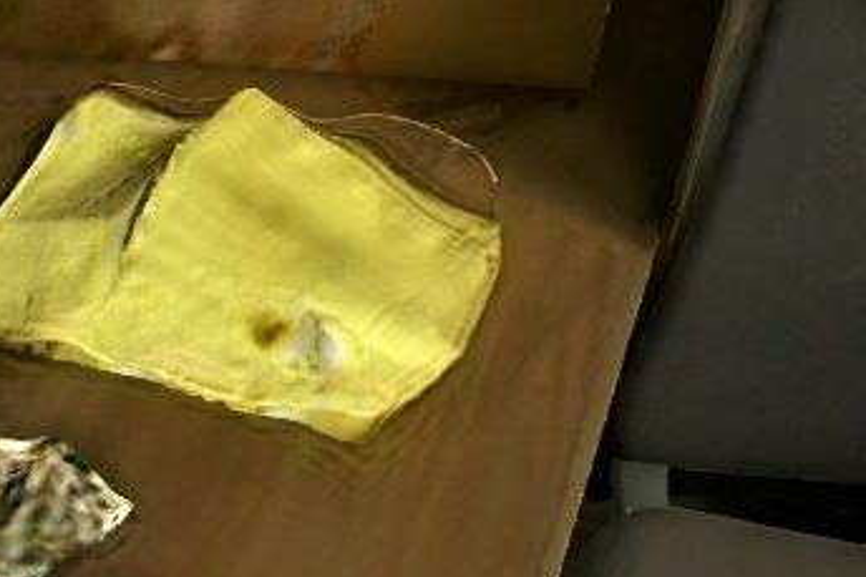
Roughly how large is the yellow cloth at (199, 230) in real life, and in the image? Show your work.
Actual size ≈ 22.5 cm
Endpoints: (20, 181), (482, 309)
Apparent size = sqrt((482 - 20)^2 + (309 - 181)^2) = 479 px
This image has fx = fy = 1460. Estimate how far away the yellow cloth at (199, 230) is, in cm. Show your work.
Distance from the camera = focal length * actual size / apparent size = 1460 * 22.5 / 479 = 68.6 cm
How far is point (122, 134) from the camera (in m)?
0.699
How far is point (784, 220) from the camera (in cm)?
65.1
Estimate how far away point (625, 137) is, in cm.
74.3
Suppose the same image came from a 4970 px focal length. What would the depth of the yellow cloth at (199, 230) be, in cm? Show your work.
Distance from the camera = focal length * actual size / apparent size = 4970 * 22.5 / 479 = 233.5 cm
